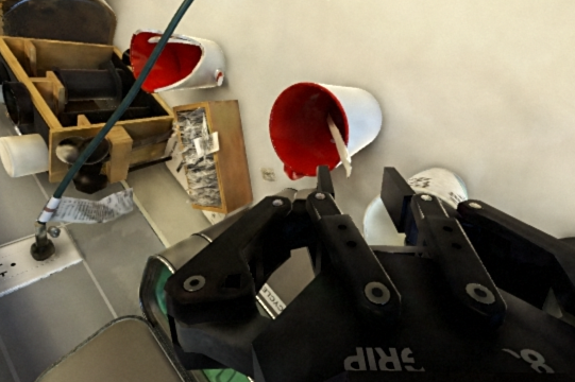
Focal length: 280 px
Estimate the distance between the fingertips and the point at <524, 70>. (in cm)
approximately 21.1 centimeters
